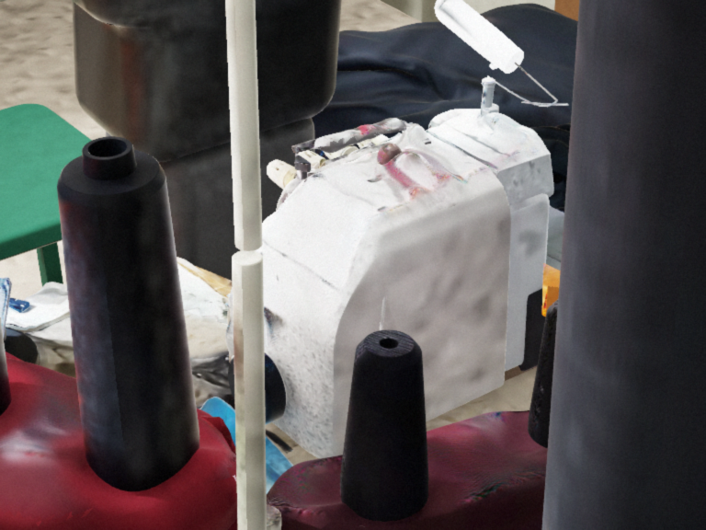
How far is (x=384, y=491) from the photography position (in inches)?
42.85

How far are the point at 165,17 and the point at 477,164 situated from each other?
0.35m

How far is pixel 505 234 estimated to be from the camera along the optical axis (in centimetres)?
140.5

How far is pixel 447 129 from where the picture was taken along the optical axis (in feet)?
4.79

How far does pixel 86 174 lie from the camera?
1.01 meters

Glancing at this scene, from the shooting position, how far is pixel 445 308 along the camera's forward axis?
4.581 ft

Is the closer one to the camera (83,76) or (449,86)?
(83,76)

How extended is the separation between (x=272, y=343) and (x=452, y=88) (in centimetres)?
102.3

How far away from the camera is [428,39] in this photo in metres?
2.45

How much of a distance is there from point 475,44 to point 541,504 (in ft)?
1.46

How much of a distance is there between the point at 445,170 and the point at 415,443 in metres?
0.36

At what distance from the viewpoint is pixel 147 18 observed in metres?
1.60

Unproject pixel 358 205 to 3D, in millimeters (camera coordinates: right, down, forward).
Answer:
(4, -43, 1358)

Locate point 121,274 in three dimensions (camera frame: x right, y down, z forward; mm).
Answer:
(-126, 5, 1015)

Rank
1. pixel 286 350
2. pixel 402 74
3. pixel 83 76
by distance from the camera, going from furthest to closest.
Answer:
pixel 402 74
pixel 83 76
pixel 286 350

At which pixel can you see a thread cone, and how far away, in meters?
(139, 436), 1.068 meters

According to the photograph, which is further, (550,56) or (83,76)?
(550,56)

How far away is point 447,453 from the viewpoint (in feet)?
3.80
